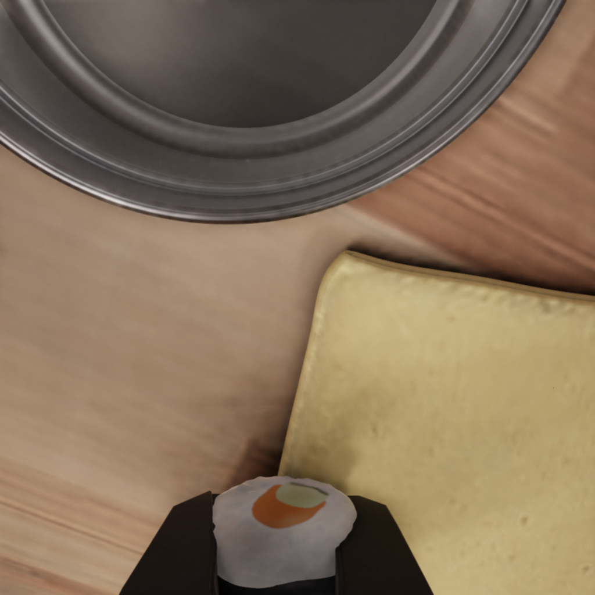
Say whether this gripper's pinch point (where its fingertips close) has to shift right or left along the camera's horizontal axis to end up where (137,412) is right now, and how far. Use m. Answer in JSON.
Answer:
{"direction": "left", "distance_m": 0.034}

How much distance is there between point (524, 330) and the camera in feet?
0.393

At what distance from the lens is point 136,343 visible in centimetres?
13.1

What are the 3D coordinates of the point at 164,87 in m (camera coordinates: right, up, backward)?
(-0.025, 0.039, -0.109)

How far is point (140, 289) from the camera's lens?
12.6cm

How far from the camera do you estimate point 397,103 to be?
0.342ft

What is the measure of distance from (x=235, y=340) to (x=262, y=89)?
0.053 metres

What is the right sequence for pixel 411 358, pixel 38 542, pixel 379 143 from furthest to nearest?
pixel 38 542, pixel 411 358, pixel 379 143

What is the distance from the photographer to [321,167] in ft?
0.307

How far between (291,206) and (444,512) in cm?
8.7

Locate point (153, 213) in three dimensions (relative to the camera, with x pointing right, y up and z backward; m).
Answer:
(-0.022, 0.013, -0.088)

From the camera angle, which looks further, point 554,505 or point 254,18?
point 554,505

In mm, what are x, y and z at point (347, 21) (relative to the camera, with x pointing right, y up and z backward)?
(9, 49, -105)

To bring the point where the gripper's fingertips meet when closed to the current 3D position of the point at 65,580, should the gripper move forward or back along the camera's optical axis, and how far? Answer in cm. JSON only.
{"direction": "forward", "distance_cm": 2.5}

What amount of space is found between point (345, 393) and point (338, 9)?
0.244ft

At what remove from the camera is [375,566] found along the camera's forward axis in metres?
0.106

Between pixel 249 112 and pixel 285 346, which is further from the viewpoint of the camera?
pixel 285 346

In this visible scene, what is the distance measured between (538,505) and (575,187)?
7.2cm

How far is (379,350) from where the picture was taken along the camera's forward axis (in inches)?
4.78

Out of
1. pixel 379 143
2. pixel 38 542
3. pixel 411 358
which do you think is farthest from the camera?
pixel 38 542

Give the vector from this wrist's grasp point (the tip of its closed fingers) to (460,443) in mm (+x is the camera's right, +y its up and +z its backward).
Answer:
(40, 20, 2)

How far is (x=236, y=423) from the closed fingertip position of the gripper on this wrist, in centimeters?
2.6

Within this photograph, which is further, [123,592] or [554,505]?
[554,505]

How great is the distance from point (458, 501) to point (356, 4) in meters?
0.107

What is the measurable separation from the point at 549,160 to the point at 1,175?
0.356 feet

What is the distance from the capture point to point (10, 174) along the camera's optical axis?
0.385ft

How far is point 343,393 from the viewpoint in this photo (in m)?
0.125
